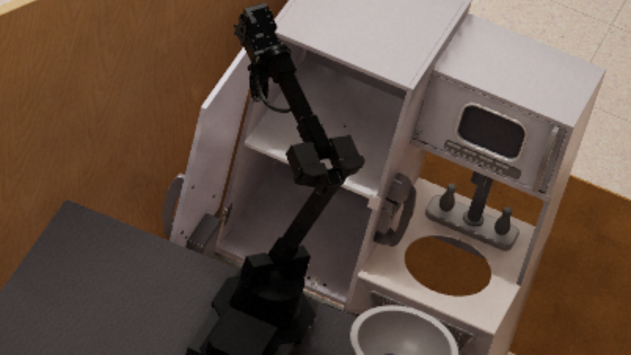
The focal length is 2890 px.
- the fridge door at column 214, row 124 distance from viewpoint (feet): 15.1
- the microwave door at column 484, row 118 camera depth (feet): 15.5
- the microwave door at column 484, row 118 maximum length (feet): 0.8
